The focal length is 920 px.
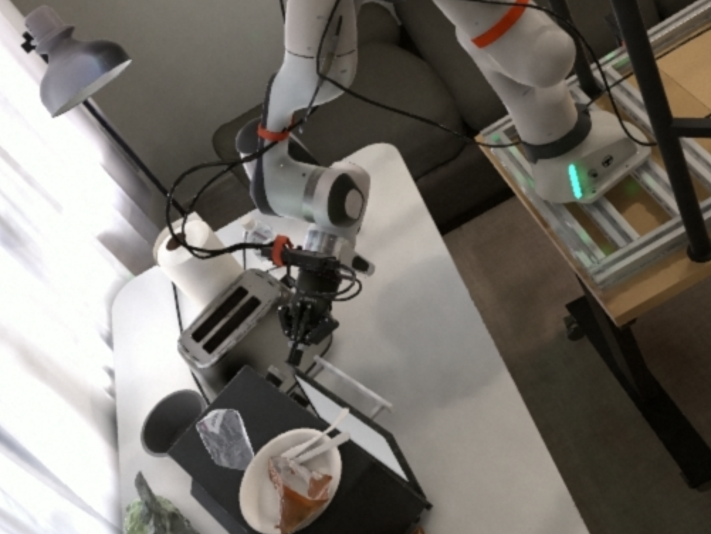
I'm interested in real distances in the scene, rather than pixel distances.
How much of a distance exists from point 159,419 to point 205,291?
0.279 m

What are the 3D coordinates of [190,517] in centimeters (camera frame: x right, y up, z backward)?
(-30.7, -46.7, -172.5)

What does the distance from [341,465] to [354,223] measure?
407mm

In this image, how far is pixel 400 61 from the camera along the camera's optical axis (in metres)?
2.945

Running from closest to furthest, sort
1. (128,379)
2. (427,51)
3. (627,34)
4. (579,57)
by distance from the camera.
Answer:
(627,34), (579,57), (128,379), (427,51)

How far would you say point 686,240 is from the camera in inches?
63.76

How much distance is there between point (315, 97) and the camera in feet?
4.582

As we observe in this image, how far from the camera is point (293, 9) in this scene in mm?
1339

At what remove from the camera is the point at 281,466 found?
142.3cm

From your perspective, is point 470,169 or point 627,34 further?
point 470,169

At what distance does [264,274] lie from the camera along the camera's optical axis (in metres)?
1.779

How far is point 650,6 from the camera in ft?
8.623

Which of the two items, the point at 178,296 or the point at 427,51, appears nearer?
the point at 178,296

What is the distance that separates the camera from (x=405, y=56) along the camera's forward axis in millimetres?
2953

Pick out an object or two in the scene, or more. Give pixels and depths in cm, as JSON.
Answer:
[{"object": "lamp", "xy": [75, 63], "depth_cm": 173.0}, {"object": "foil package", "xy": [287, 520], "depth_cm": 132.1}]

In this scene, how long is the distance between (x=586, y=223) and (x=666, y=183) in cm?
16.0

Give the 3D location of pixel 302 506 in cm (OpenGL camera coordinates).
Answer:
(-7.4, -33.4, -129.9)

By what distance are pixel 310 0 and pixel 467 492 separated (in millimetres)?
805
